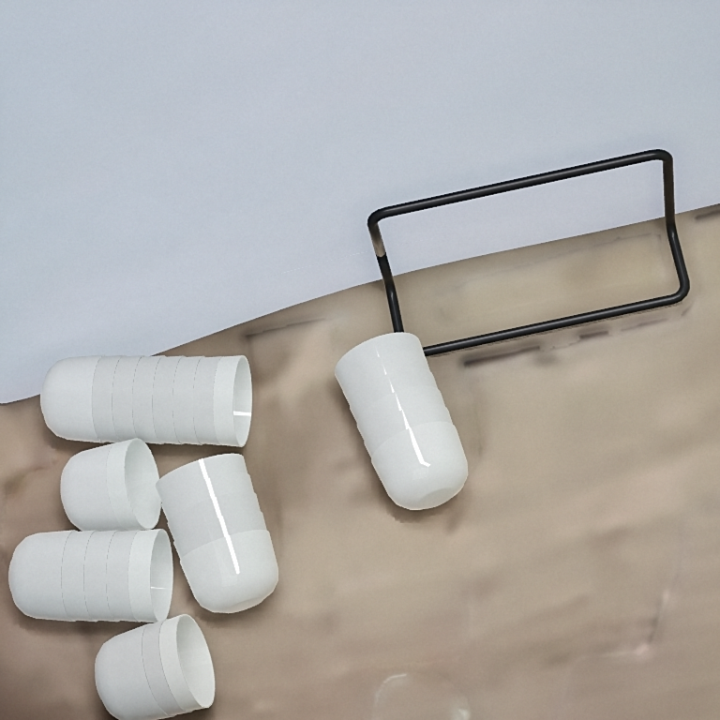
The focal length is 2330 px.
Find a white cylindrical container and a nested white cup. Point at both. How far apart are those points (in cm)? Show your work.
White cylindrical container: at (432, 476), depth ≈ 111.5 cm
Nested white cup: at (168, 373), depth ≈ 115.3 cm
Offset across the image ≈ 13.9 cm
Depth offset = 115.3 − 111.5 = 3.8 cm
Straight-line distance = √(offset across the image² + depth offset²) = √(13.9² + 3.8²) = 14.4 cm
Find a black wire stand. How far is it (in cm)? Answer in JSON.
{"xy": [478, 339], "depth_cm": 118.0}
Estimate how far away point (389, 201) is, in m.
1.140
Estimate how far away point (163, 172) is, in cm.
106.5
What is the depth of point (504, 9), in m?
1.013
